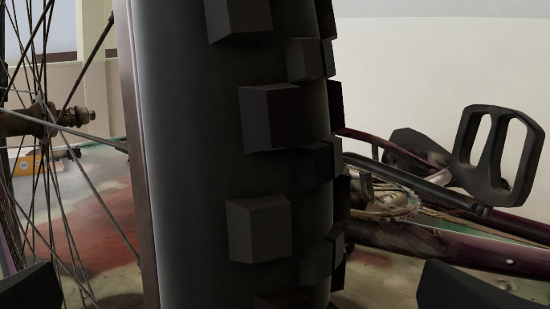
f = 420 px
(1) Tell me the sideways offset of point (385, 169) relative to the end effector.
Solution: 15.2 cm to the right
(2) Robot self-check: advance 60 cm in gripper direction; still short of point (385, 169)? Write 1 for yes and 0 for no.
Solution: 0
